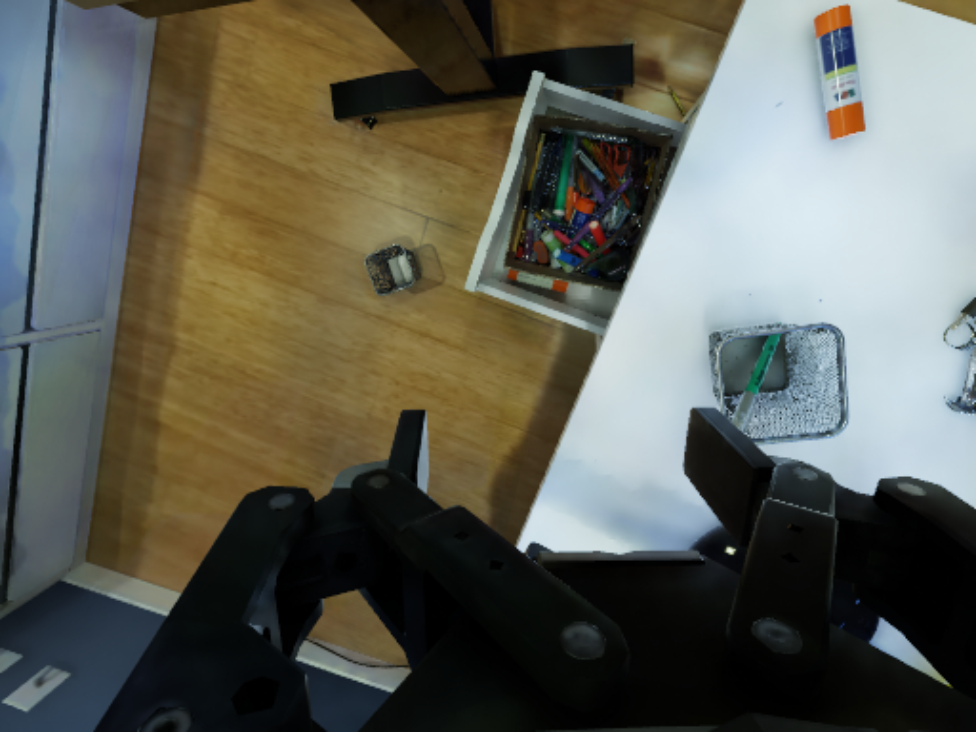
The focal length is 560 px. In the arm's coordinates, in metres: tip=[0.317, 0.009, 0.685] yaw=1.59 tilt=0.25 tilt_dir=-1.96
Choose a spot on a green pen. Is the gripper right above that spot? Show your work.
Green pen: at (753, 384)
Where the gripper would land: (585, 270)
Error right in the picture ~ 0.160 m
Error up in the picture ~ -0.076 m
Picture right, in the arm's axes = (cos(yaw), sin(yaw)) = (cos(1.59), sin(1.59)) = (-0.019, 1.000)
Picture up, in the arm's axes = (-sin(yaw), cos(yaw)) = (-1.000, -0.019)
Move = error right * picture right + error up * picture up = 0.160 * (-0.019, 1.000) + (-0.076) * (-1.000, -0.019) = (0.073, 0.161) m
Goal = tip + move = (0.317, 0.009) + (0.073, 0.161) = (0.390, 0.170) m
Distance to move = sqrt(0.073**2 + 0.161**2) = 0.177 m
Lined up (within 0.02 m)? 0.177 >= 0.02, so no
